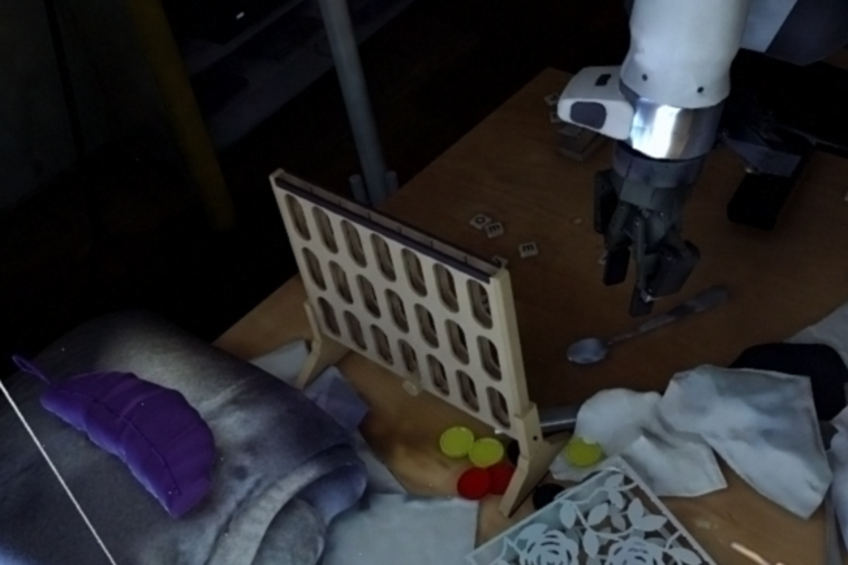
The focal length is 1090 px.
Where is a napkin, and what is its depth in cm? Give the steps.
Pixel: (719, 406)
Endpoints: (695, 368), (830, 469)
Span in the image = sqrt((830 - 695)^2 + (469 - 368)^2) = 169 px
True span: about 14.2 cm
Depth = focal length * true span / span in the image = 1090 * 14.2 / 169 = 91.6 cm
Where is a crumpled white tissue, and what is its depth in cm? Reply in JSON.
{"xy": [628, 415], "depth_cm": 97.1}
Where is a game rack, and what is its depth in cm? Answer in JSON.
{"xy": [427, 372], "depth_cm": 97.8}
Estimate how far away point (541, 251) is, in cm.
119.9
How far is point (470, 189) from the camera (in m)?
1.30
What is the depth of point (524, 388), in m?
0.90
